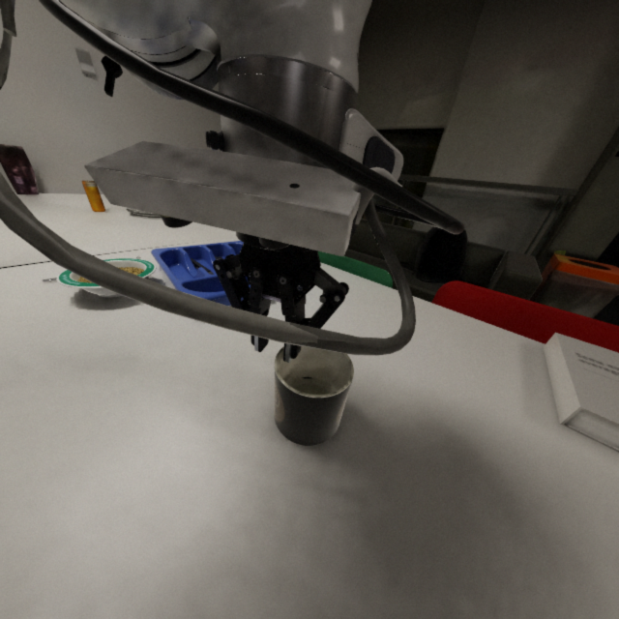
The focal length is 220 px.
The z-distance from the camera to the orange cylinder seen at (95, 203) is 44.1 in.
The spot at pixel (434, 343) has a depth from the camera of 17.8 in.
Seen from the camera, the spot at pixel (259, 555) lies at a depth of 7.1 in.
